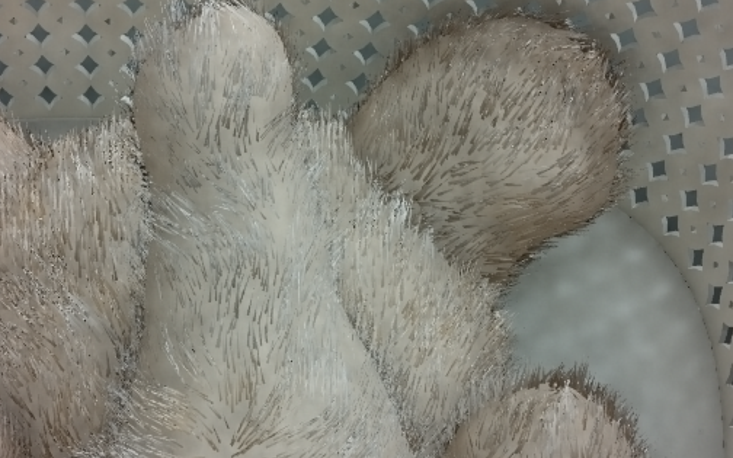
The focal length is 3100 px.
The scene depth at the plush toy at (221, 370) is 59.3 cm.
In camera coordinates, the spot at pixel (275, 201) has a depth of 59.7 cm.
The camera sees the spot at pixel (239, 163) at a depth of 59.3 cm.
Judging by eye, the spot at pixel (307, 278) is 60.2 cm from the camera.
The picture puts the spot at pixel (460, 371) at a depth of 67.1 cm.
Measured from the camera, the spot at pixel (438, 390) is 66.1 cm away.
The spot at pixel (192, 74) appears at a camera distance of 58.9 cm.
